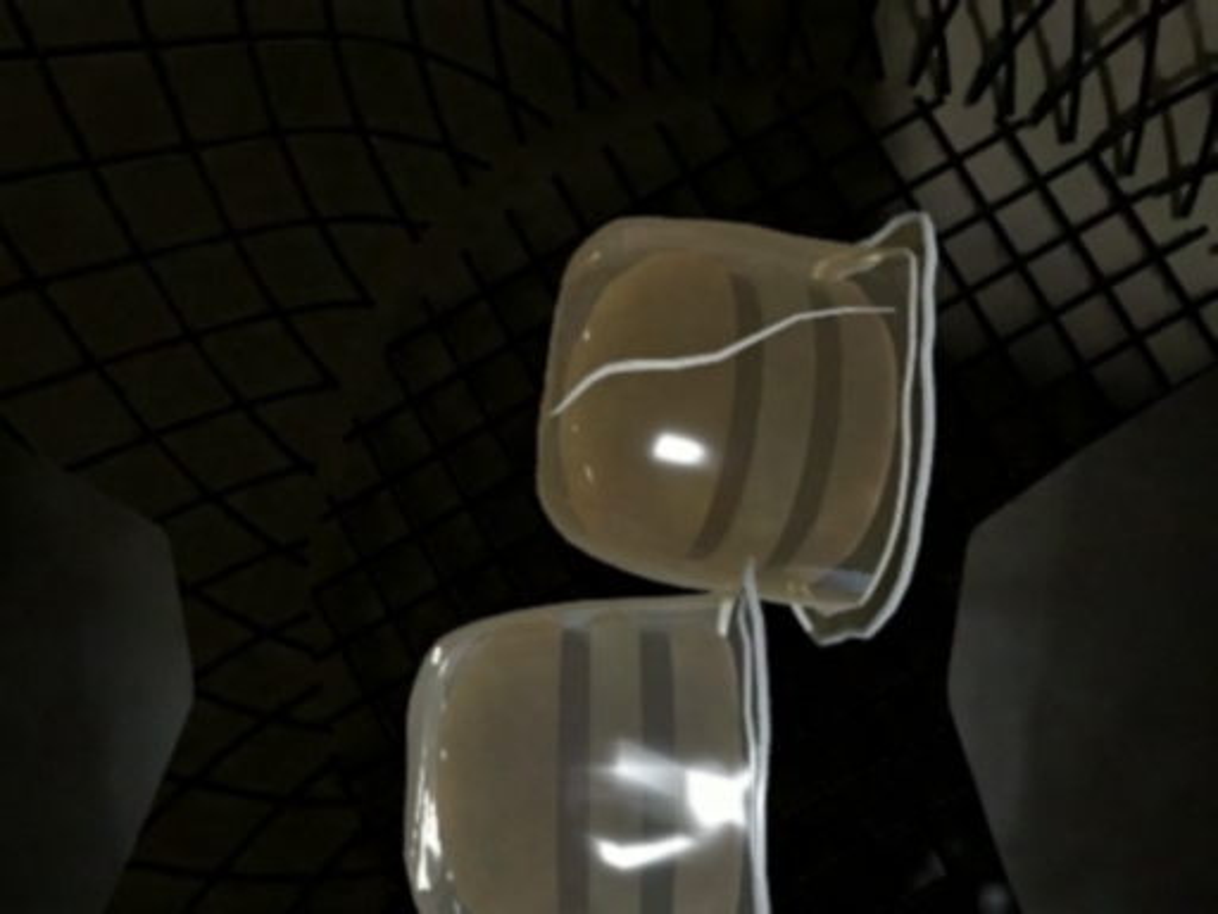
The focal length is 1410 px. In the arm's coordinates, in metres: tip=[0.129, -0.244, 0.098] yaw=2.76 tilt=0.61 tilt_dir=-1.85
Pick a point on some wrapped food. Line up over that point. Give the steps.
Wrapped food: pixel (676, 470)
Going straight down, the gripper lands at: (612, 605)
Offset right in the image ≈ 0.006 m
Offset up in the image ≈ 0.010 m
Image right, in the arm's axes = (cos(yaw), sin(yaw)) = (cos(2.76), sin(2.76)) = (-0.928, 0.372)
Image up, in the arm's axes = (-sin(yaw), cos(yaw)) = (-0.372, -0.928)
Move = offset right * image right + offset up * image up = 0.006 * (-0.928, 0.372) + 0.010 * (-0.372, -0.928) = (-0.009, -0.007) m
New position = tip + move = (0.129, -0.244) + (-0.009, -0.007) = (0.120, -0.251) m
Distance to move = sqrt((-0.009)^2 + (-0.007)^2) = 0.011 m
Lined up before moving (within 0.02 m)? 0.011 < 0.02, so yes
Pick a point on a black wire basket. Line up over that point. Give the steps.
Black wire basket: pixel (997, 343)
Going straight down, the gripper lands at: (612, 605)
Offset right in the image ≈ 0.036 m
Offset up in the image ≈ 0.025 m
Image right, in the arm's axes = (cos(yaw), sin(yaw)) = (cos(2.76), sin(2.76)) = (-0.928, 0.372)
Image up, in the arm's axes = (-sin(yaw), cos(yaw)) = (-0.372, -0.928)
Move = offset right * image right + offset up * image up = 0.036 * (-0.928, 0.372) + 0.025 * (-0.372, -0.928) = (-0.043, -0.010) m
New position = tip + move = (0.129, -0.244) + (-0.043, -0.010) = (0.086, -0.254) m
Distance to move = sqrt((-0.043)^2 + (-0.010)^2) = 0.044 m
Lined up before moving (within 0.02 m)? 0.044 >= 0.02, so no
